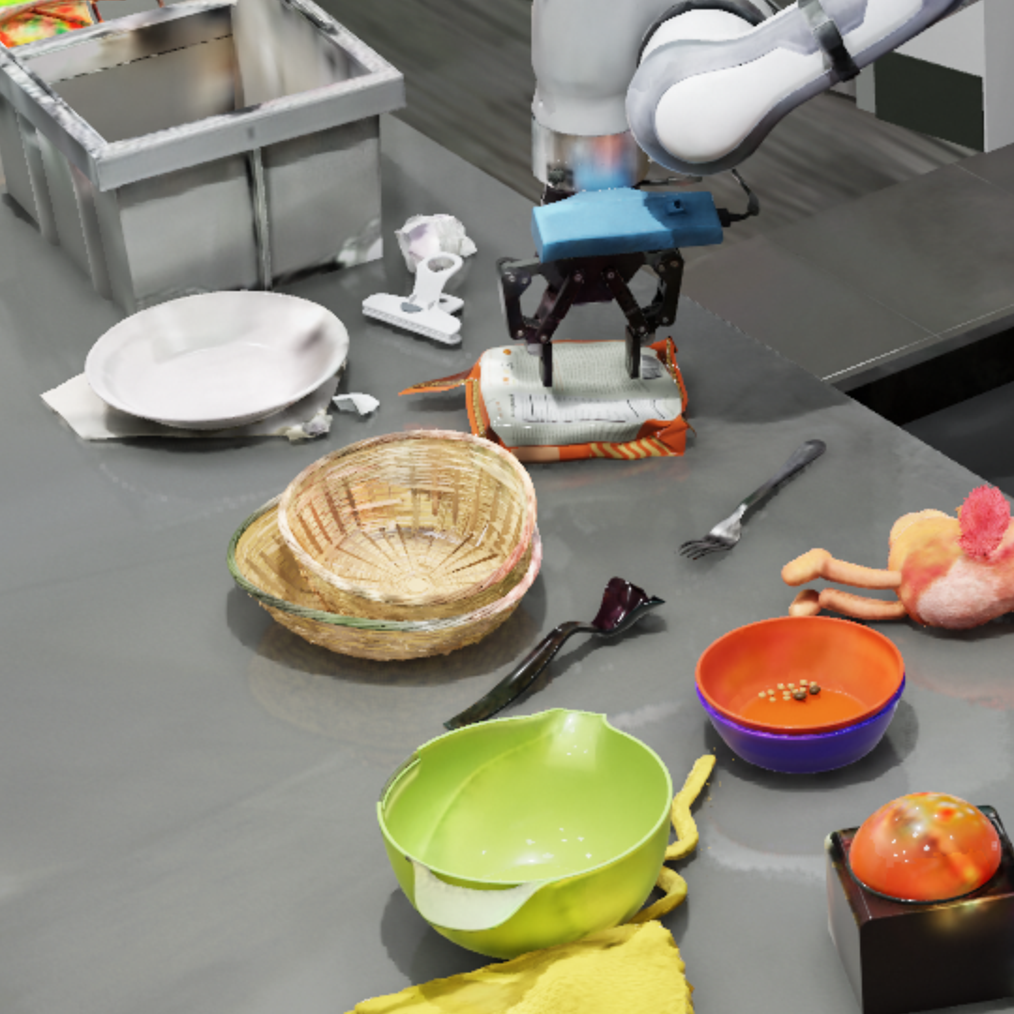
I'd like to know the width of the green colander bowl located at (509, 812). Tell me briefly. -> The green colander bowl located at (509, 812) measures 19 centimeters across.
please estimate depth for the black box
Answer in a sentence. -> In camera coordinates, the black box has a depth of 259 centimeters.
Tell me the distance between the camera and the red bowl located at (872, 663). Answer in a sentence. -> From the viewpoint of this photo, the red bowl located at (872, 663) is 290 centimeters away.
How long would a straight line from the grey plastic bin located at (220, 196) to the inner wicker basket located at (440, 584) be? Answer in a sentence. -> The straight-line distance between the grey plastic bin located at (220, 196) and the inner wicker basket located at (440, 584) is 53 centimeters.
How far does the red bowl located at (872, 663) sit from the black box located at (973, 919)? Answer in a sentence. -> In the real scene, the black box located at (973, 919) and the red bowl located at (872, 663) are separated by 35 centimeters, point to point.
